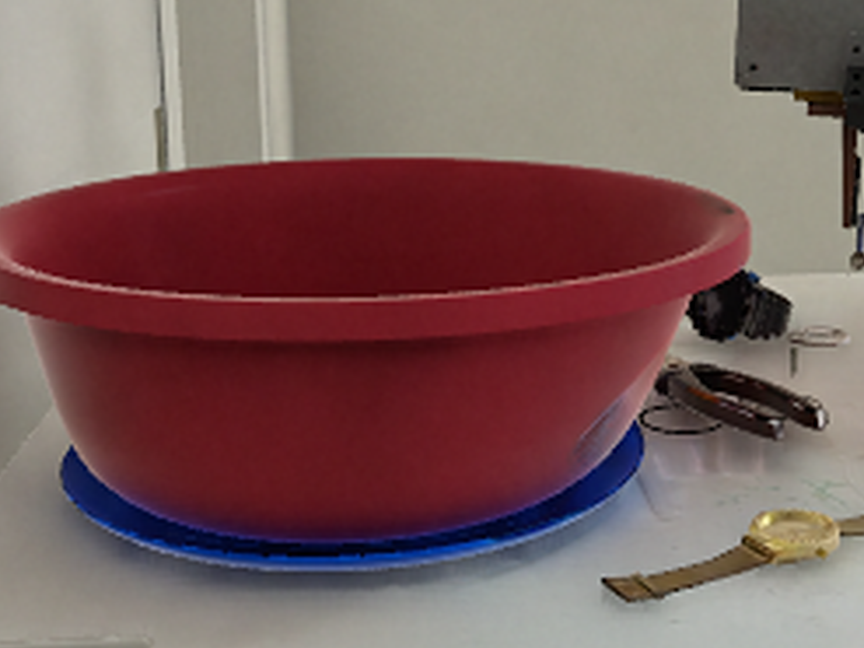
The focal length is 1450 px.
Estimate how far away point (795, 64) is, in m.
0.762
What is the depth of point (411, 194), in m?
0.837
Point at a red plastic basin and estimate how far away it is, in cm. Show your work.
Pixel: (288, 397)
Endpoints: (34, 350), (668, 350)
Size in the image = 668 - 34 = 634 px
Actual size ≈ 26.2 cm
Distance = focal length · actual size / size in the image = 1450 · 26.2 / 634 = 59.9 cm
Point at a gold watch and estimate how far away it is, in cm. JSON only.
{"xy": [760, 548], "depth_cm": 60.7}
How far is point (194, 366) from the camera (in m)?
0.544
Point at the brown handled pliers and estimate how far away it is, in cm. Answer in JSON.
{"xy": [697, 394], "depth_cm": 77.6}
